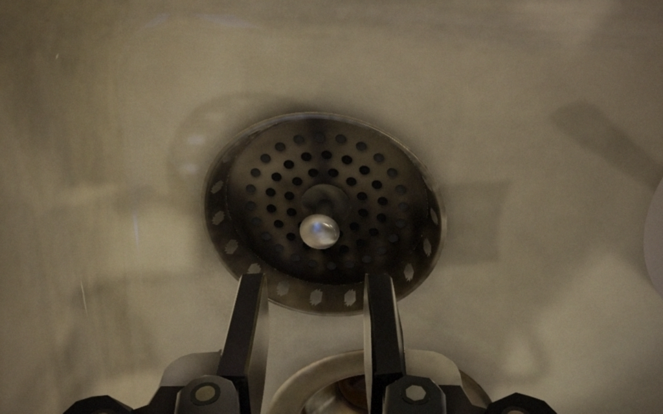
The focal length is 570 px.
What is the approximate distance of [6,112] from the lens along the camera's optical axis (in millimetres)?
181

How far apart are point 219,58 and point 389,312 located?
0.355 ft

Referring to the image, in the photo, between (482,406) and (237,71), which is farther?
(482,406)

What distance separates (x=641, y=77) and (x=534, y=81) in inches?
1.37

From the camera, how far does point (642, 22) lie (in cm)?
18.0

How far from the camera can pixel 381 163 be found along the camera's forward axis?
0.189 m

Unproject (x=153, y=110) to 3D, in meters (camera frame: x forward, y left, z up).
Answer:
(0.203, 0.063, 0.034)

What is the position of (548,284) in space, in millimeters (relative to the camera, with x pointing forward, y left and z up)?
(231, -87, -31)

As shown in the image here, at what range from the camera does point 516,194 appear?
0.213 m

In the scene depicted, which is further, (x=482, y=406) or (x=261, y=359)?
(x=482, y=406)

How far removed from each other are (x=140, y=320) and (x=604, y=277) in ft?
0.623

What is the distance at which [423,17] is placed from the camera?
0.183 metres

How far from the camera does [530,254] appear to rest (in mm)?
225

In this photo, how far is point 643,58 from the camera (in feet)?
0.615

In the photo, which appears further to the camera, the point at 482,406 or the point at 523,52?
the point at 482,406

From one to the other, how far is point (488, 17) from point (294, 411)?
0.191 metres

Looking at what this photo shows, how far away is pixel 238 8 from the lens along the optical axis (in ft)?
0.607
